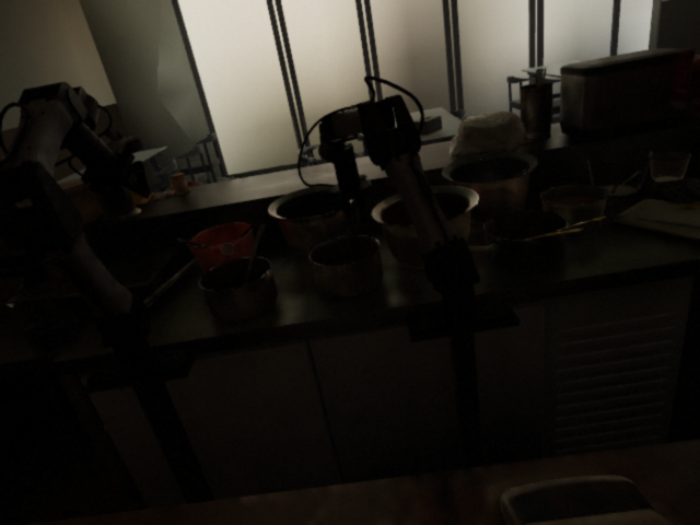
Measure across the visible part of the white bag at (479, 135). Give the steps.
Physical size ≈ 22.8 cm
Opposite edges: (451, 140), (524, 128)
Apparent size = √((524 - 451)² + (140 - 128)²) = 74 px
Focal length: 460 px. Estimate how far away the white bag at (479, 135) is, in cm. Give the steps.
Distance = focal length · physical size / apparent size = 460 · 22.8 / 74 = 141.7 cm
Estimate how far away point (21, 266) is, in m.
1.469
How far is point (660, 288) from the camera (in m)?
1.058
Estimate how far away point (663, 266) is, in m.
0.983
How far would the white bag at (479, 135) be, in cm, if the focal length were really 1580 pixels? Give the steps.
Distance = focal length · physical size / apparent size = 1580 · 22.8 / 74 = 486.8 cm
